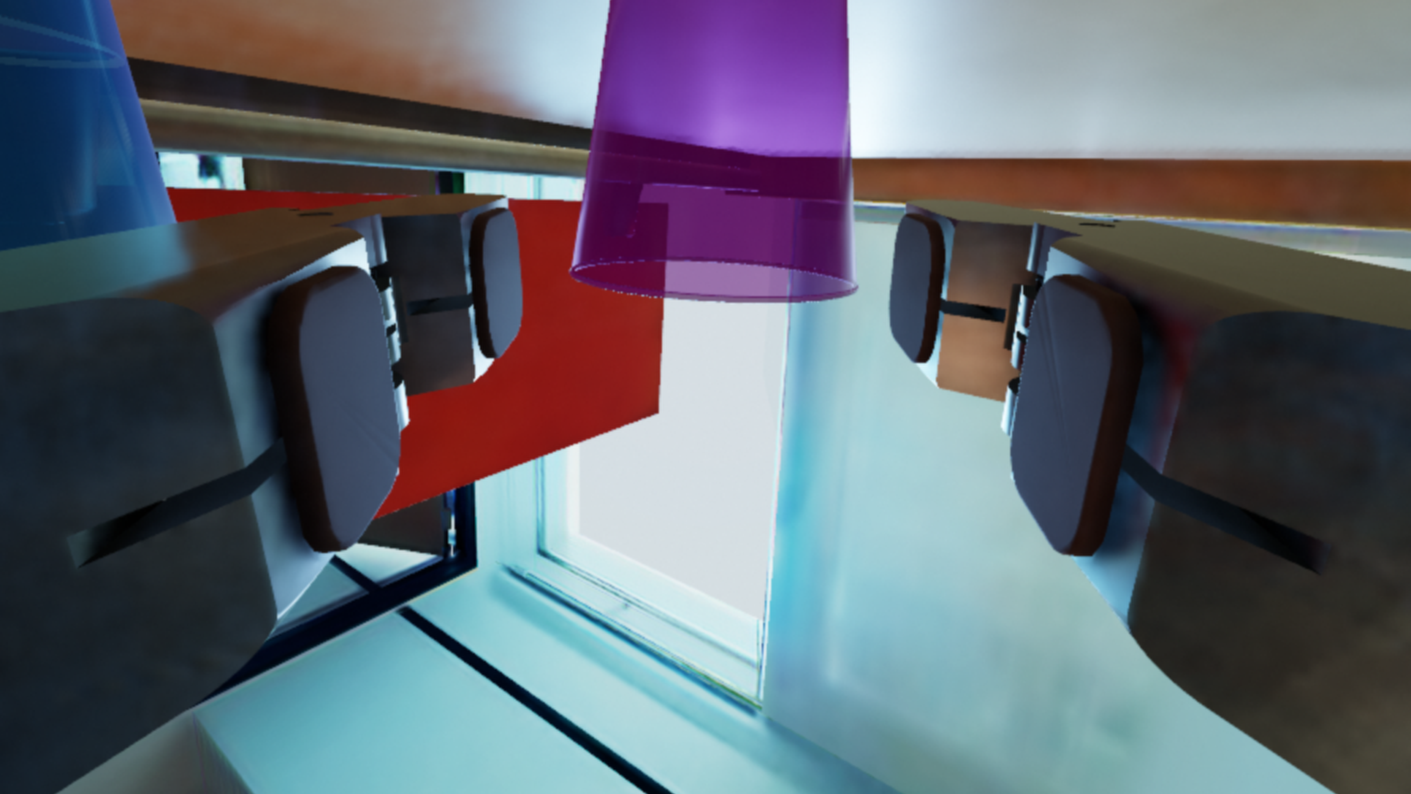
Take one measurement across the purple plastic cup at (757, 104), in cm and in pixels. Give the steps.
Real span ~ 6.0 cm
Edge pixels: (597, 99), (850, 108)
Apparent span = sqrt((850 - 597)**2 + (108 - 99)**2) = 253 px
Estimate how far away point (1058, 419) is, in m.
0.068
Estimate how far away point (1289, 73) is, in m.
0.248
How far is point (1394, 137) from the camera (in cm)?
39.9
